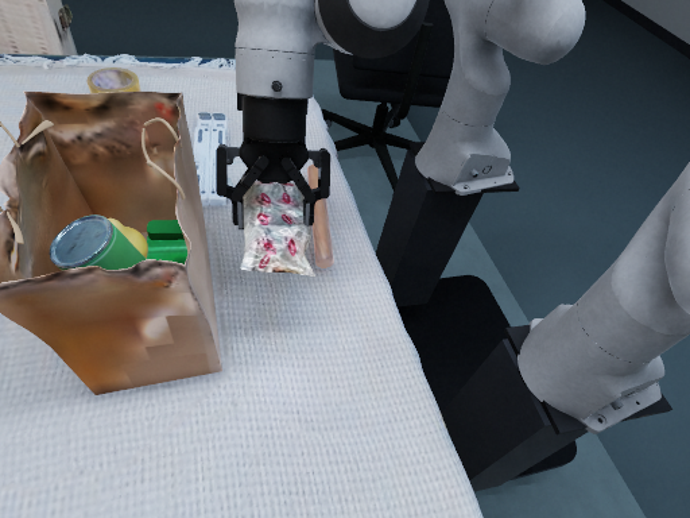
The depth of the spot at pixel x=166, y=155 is 26 in.
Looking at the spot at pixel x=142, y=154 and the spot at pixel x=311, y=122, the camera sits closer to the spot at pixel x=142, y=154.
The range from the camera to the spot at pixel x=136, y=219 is 28 in.
